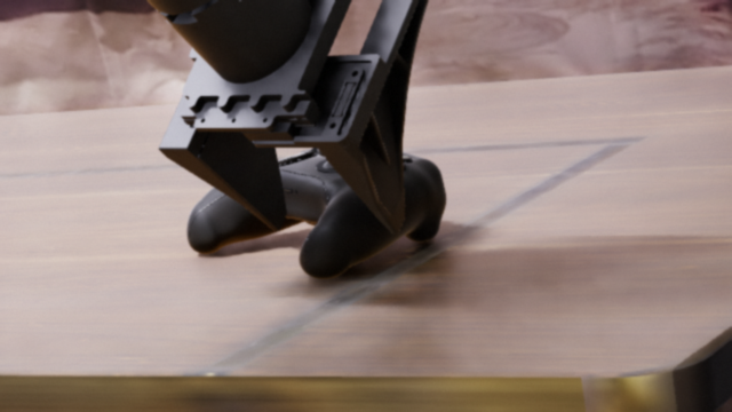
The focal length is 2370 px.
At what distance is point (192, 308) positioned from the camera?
118.7cm

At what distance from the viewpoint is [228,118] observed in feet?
3.756

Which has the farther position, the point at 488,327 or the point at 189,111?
the point at 189,111

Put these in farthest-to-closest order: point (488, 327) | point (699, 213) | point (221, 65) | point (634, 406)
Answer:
point (699, 213), point (221, 65), point (488, 327), point (634, 406)

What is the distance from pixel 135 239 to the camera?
4.556 ft

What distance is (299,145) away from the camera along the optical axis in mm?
1130

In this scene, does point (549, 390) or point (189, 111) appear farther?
point (189, 111)

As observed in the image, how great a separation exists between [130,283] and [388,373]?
0.295 metres

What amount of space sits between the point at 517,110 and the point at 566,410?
2.260ft

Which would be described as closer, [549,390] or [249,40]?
[549,390]

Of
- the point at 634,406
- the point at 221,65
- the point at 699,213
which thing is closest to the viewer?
the point at 634,406

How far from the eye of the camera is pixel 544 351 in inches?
39.52

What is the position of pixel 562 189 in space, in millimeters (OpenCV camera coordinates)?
(111, -9, 1343)

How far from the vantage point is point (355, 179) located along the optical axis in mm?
1139

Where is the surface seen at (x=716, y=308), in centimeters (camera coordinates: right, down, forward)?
(15.3, 4.5, 103.1)

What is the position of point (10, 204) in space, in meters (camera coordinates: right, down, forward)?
(-0.236, -0.001, 1.577)

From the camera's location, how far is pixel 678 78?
1671 millimetres

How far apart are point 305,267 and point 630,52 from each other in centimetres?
61.6

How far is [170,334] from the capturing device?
1.139 metres

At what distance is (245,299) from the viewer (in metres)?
1.190

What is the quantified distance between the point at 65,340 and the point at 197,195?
1.159ft

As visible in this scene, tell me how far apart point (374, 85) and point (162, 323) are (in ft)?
0.524

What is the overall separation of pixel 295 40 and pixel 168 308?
159 mm
